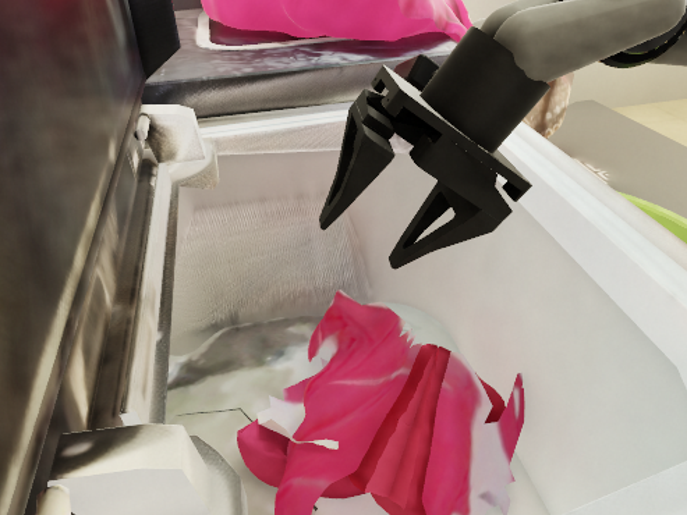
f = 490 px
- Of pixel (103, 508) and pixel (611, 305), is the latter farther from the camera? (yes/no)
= Yes
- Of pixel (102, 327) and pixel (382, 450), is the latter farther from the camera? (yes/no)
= Yes
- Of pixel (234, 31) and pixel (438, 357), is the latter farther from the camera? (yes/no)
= No
